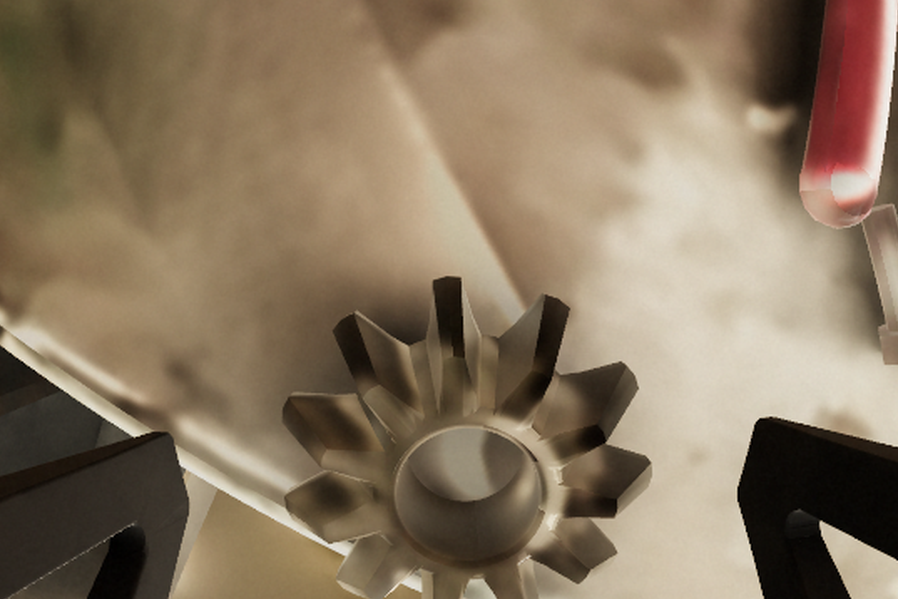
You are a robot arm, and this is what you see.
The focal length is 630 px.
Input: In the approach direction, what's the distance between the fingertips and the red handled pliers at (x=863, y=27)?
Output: 2.8 centimetres
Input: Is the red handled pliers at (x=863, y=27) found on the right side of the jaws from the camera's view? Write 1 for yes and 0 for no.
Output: 1
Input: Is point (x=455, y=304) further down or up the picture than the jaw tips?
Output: up
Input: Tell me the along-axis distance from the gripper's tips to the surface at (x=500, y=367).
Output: 1.2 centimetres
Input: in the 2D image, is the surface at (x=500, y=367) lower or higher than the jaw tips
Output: higher
